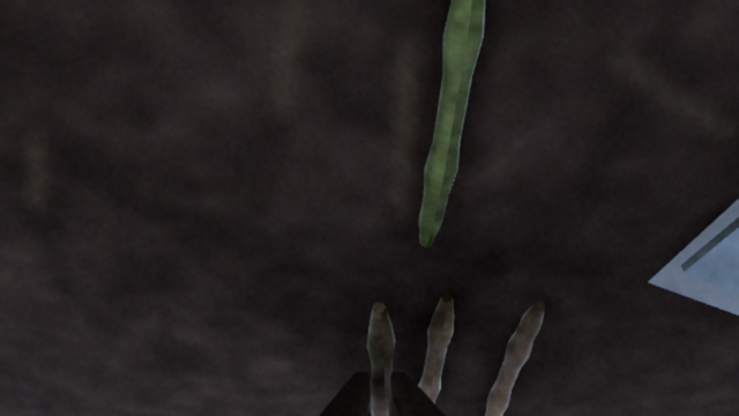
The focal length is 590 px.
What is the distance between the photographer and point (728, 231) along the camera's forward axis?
126mm

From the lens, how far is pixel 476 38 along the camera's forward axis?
9.4 centimetres

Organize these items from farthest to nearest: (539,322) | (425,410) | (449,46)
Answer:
(539,322)
(425,410)
(449,46)

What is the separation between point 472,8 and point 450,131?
23mm

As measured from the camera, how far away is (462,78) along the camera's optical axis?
99 mm

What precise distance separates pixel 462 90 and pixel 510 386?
0.101 metres

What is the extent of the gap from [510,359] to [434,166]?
7.1 cm

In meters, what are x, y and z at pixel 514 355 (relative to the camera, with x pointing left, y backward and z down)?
(-0.038, -0.156, 0.039)

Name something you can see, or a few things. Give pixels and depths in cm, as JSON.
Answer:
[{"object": "long green stem", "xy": [438, 162], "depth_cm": 11.2}, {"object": "cutting", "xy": [532, 319], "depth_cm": 14.4}]

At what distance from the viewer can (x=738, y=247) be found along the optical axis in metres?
0.128

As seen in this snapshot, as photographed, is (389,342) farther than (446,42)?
Yes

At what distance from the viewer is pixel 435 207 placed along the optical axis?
120 mm

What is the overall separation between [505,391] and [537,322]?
3.5 cm

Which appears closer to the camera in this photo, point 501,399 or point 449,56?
point 449,56

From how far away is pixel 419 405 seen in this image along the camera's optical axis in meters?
0.124

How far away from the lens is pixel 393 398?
128mm

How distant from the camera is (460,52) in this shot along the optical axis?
0.096 m

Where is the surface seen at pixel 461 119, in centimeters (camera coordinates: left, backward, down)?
(-1.7, -10.6, -1.6)
